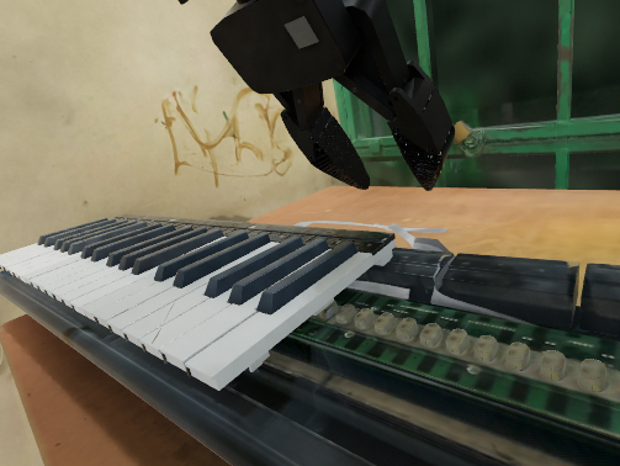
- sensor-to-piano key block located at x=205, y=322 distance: 214 millimeters
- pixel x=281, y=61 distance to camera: 199 millimeters
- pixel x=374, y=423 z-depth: 176 millimeters
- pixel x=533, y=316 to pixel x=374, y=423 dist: 117 millimeters
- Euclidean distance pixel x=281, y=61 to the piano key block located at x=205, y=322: 153 millimeters
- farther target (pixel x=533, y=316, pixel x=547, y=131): pixel x=547, y=131
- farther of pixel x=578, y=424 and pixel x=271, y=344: pixel x=271, y=344
